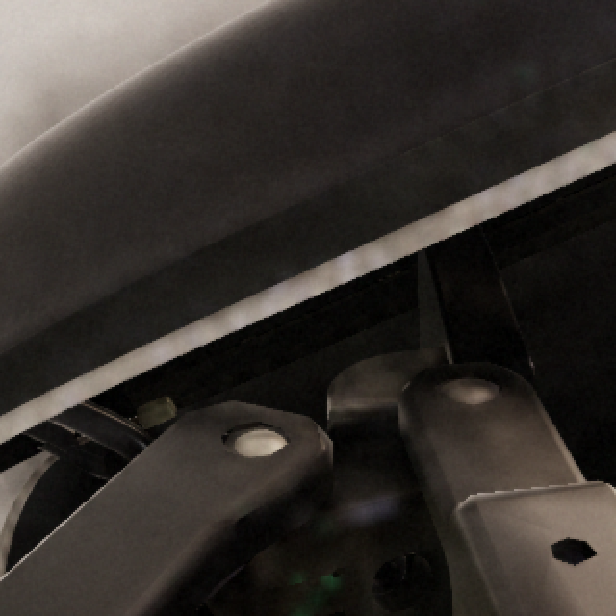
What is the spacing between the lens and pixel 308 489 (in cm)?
11.5

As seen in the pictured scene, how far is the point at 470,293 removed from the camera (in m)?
0.145

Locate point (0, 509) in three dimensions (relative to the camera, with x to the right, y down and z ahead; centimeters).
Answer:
(-4.6, 3.0, 21.8)

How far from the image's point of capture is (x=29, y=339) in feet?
0.459

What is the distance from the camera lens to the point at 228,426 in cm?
12.0

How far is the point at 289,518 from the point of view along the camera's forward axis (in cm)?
11.3

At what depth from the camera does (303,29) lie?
0.139 meters

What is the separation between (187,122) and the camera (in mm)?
139

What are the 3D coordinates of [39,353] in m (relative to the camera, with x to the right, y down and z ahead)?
(-0.026, 0.004, 0.139)

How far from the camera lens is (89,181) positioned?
143 millimetres

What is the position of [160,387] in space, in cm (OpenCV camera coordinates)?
(-2.1, 1.1, 20.4)

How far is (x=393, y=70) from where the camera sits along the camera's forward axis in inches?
5.22
